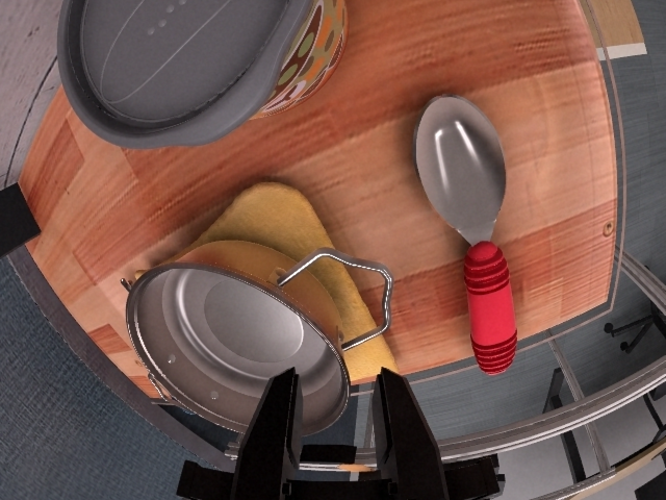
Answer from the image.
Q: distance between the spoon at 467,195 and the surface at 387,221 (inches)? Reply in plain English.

1.3 in or so.

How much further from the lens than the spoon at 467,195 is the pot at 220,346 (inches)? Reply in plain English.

1.8 in, approximately.

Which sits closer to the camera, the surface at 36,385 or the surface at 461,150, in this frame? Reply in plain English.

the surface at 461,150

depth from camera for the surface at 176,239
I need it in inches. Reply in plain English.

Around 5.2 in.

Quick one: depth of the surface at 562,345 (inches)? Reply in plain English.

It's 43.1 in away.

